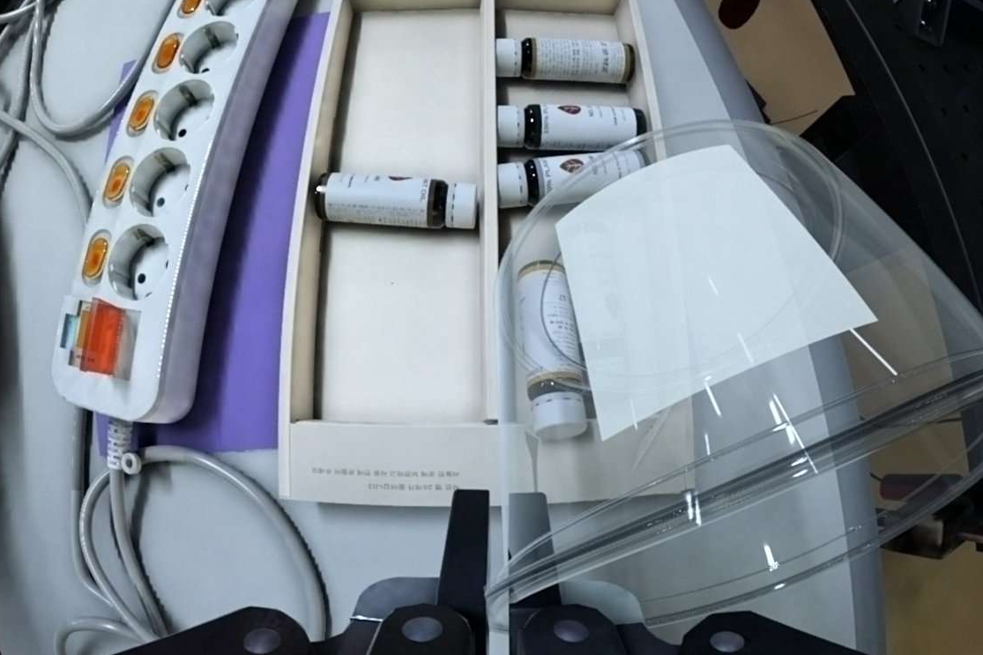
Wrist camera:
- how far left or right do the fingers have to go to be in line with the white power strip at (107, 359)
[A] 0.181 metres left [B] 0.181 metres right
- A
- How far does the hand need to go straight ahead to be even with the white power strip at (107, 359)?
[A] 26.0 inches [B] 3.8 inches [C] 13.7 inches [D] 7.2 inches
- B
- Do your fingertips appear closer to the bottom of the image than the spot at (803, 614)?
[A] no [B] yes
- A
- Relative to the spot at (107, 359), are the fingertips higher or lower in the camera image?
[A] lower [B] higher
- A
